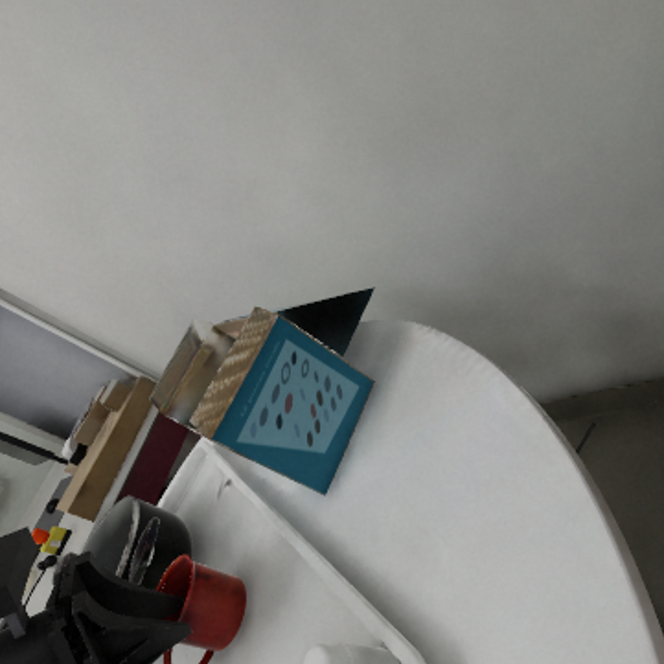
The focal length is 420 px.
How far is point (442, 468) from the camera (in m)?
0.39
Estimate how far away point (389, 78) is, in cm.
54.7
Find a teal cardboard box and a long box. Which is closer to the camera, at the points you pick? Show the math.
Teal cardboard box: at (230, 365), depth ≈ 43.3 cm
Long box: at (127, 425), depth ≈ 137.8 cm
Compare the depths: 43.3 < 137.8
Closer to the camera: teal cardboard box
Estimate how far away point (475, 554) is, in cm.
32.7
